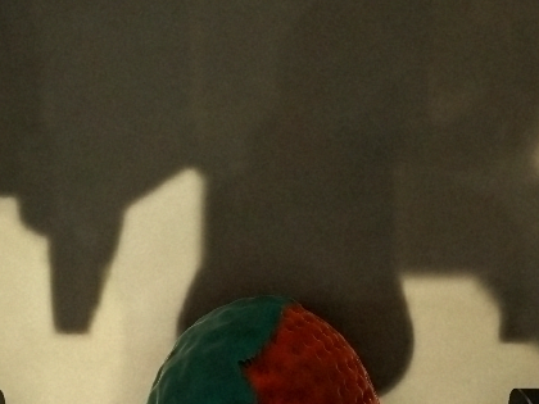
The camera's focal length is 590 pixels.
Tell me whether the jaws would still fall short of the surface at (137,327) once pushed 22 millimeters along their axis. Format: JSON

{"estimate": false}

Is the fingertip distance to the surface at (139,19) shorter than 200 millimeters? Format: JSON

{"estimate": true}

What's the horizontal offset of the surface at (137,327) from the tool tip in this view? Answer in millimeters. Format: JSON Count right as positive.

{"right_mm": -26}

